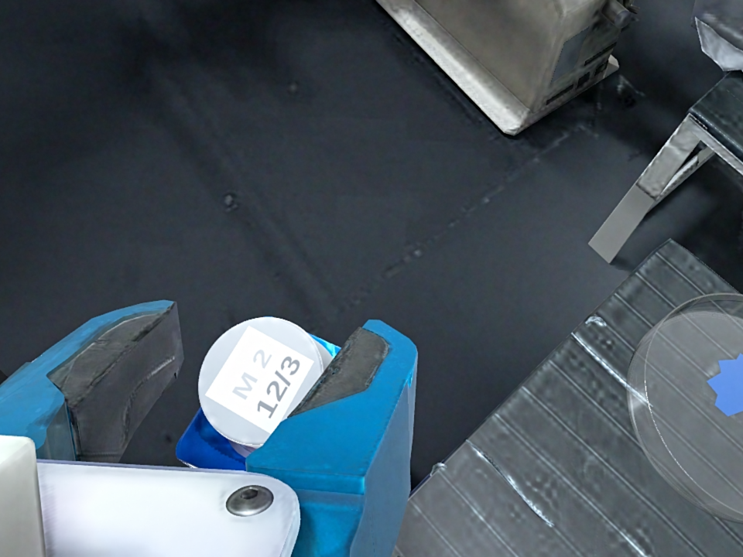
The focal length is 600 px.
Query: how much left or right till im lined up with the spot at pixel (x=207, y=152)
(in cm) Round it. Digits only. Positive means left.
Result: 14
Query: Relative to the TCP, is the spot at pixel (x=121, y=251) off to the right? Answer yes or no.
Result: no
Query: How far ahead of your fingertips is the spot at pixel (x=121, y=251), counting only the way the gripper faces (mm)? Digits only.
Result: 187
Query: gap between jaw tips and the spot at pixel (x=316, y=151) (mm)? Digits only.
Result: 292
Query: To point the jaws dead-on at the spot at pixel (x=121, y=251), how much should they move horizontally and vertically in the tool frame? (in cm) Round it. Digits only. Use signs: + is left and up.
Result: (18, -4)
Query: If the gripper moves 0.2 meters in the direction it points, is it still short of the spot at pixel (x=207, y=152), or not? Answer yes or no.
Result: yes
